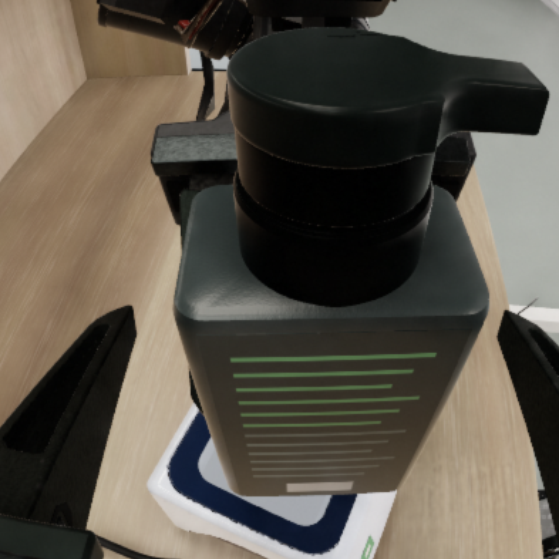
1. Measured only along the gripper's pointing direction, how far away from the fingertips is the surface at (438, 545)?
Options: 1.5 centimetres | 4.7 centimetres | 0.8 centimetres | 2.6 centimetres
2.6 centimetres
2. What side-to-side motion aligns the claw with the surface at (148, 470)?
Options: right: 9.0 centimetres | left: 9.0 centimetres
left: 9.0 centimetres
3. Where is the surface at (285, 13) left-right relative to the gripper fingers, and how far?
left: 1.0 centimetres
4. How big is the sideways gap from the hand to the surface at (438, 545), and which way?
Options: right: 7.7 centimetres | left: 7.7 centimetres
right: 7.7 centimetres
